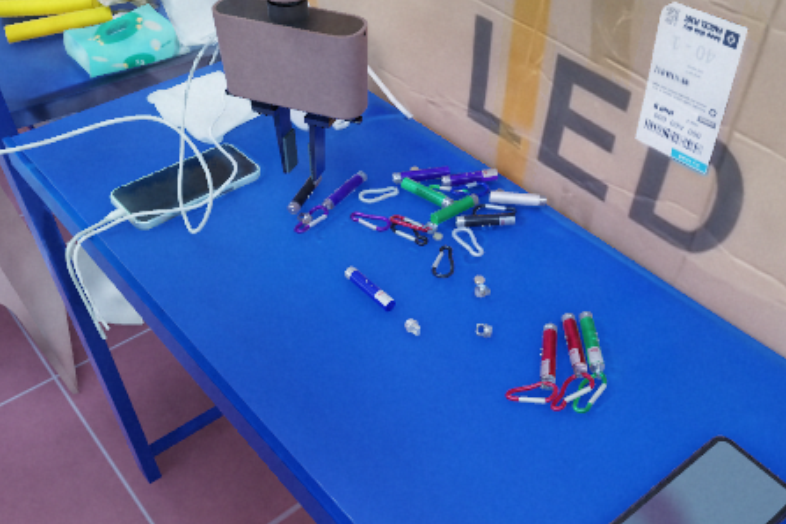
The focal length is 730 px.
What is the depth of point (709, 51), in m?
0.58
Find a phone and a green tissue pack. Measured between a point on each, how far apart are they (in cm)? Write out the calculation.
Phone: pixel (741, 493), depth ≈ 55.2 cm
Green tissue pack: pixel (145, 23), depth ≈ 99.2 cm
Offset in the image plane ≈ 80.0 cm
Depth offset = 99.2 - 55.2 = 44.0 cm
Straight-line distance = sqrt(offset in the image plane^2 + depth offset^2) = sqrt(80.0^2 + 44.0^2) = 91.3 cm
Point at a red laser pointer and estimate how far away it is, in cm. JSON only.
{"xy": [549, 368], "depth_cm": 62.6}
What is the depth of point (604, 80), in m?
0.68
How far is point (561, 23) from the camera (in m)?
0.68
